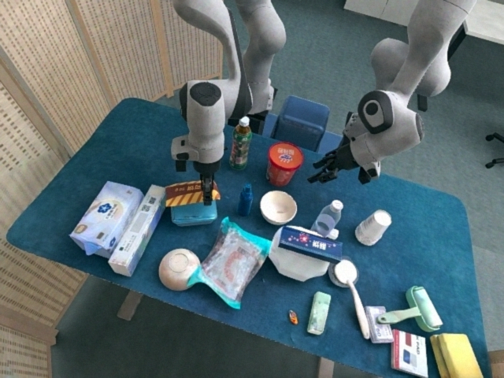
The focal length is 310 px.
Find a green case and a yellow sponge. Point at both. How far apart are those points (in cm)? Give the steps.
Green case: at (314, 324), depth ≈ 80.2 cm
Yellow sponge: at (452, 351), depth ≈ 77.6 cm
Gap in the image plane ≈ 34.9 cm
Depth gap = 80.2 - 77.6 = 2.6 cm
Distance = sqrt(gap in the image plane^2 + depth gap^2) = sqrt(34.9^2 + 2.6^2) = 35.0 cm
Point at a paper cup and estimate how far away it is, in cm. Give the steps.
Location: (371, 229)
Edge pixels: (364, 236), (388, 213)
Size in pixels = sqrt((388 - 364)^2 + (236 - 213)^2) = 33 px
True size ≈ 10.2 cm
Distance = focal length * true size / size in pixels = 310 * 10.2 / 33 = 95.8 cm
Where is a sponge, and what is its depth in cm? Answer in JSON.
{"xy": [440, 365], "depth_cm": 79.8}
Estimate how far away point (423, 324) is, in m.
0.835
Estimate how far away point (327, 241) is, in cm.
80.4
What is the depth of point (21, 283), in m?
1.075
